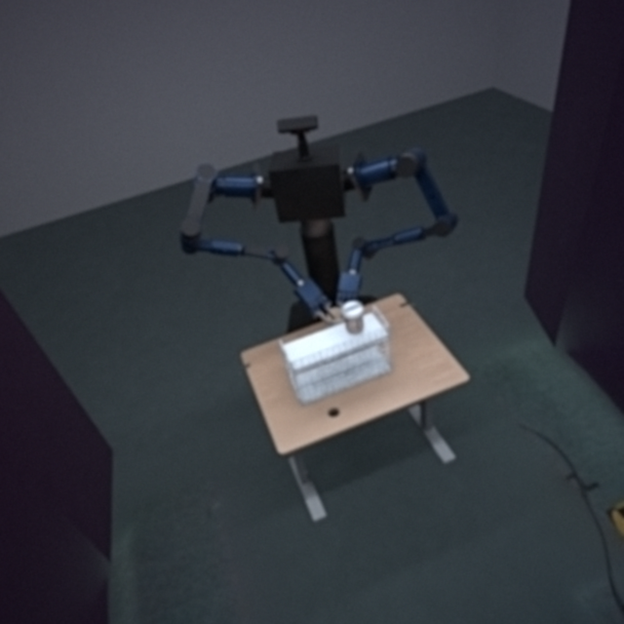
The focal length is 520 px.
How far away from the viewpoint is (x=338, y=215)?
2163 mm

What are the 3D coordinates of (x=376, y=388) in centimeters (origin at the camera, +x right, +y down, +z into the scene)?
(25.6, 30.2, 204.0)

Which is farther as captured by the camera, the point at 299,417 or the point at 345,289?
the point at 345,289

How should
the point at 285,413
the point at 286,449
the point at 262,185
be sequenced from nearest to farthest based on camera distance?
the point at 286,449, the point at 285,413, the point at 262,185

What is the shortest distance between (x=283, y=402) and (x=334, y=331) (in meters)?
0.35

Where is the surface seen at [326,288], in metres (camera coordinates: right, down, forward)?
(0.067, -0.113, 2.440)

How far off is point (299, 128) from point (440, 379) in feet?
3.63

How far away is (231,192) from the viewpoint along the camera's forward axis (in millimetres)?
2124

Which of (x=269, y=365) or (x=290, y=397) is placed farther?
(x=269, y=365)

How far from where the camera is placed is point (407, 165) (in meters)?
1.94

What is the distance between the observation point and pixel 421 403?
8.072 feet

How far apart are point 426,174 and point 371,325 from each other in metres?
0.64

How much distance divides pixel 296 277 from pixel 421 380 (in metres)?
0.65

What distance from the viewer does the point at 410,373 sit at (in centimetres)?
207.1

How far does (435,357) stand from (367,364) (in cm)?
28.0

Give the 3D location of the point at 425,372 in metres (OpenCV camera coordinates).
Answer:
(0.454, 0.243, 2.063)

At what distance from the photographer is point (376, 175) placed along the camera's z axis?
2.04m

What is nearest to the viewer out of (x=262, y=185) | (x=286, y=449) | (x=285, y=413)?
(x=286, y=449)

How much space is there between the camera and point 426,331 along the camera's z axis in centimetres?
223.3

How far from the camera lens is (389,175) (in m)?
2.02

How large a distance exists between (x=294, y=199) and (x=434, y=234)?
583 millimetres

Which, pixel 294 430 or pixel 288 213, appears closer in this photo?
pixel 294 430

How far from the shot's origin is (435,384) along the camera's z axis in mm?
2012
